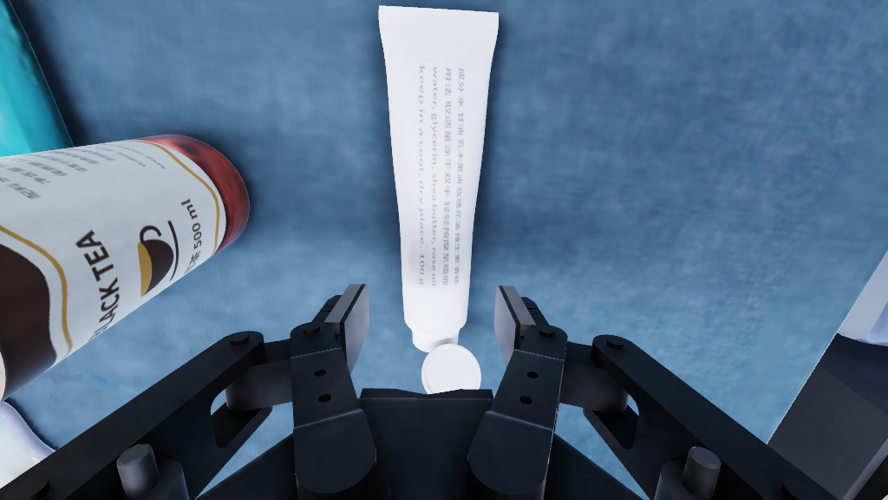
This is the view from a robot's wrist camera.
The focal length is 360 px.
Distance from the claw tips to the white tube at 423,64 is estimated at 4.2 inches.
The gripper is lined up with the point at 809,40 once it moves 7.1 inches to the right and 4.5 inches up.
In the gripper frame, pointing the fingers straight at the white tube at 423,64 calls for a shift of 0.1 inches to the left and 3.9 inches up.
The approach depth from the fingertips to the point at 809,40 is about 2.1 inches.
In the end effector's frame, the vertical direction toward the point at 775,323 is down.
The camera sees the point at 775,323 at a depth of 9.2 inches.
